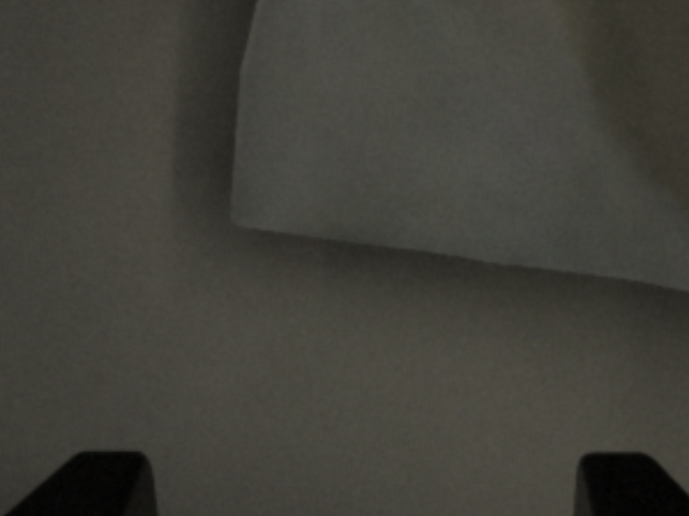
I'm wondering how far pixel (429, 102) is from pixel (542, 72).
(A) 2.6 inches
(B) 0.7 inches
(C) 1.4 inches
(B)
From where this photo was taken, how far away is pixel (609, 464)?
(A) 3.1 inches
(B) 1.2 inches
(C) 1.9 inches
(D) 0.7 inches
(A)
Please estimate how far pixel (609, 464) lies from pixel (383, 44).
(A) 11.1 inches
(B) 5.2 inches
(B)
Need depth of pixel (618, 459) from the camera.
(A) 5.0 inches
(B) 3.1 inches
(B)
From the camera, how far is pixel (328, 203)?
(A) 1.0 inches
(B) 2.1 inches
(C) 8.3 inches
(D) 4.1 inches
(C)
